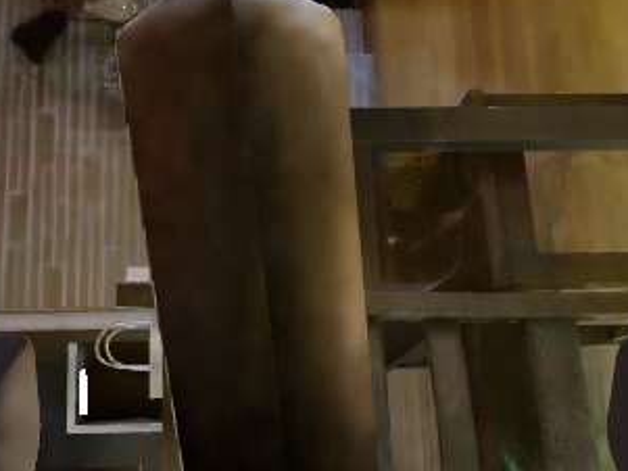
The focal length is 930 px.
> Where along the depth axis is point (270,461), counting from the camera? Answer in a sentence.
The z-distance from the camera to point (270,461) is 64 millimetres.
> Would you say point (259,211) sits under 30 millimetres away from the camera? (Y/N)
N
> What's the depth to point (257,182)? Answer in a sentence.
Relative to the camera, point (257,182) sits at a depth of 66 millimetres.
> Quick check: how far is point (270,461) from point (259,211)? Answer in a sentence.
Measured in 3D, the distance from point (270,461) to point (259,211) is 17 millimetres.
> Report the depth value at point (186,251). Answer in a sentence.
The distance from the camera to point (186,251) is 68 millimetres.
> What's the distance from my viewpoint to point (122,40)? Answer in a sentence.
The depth of point (122,40) is 72 millimetres.
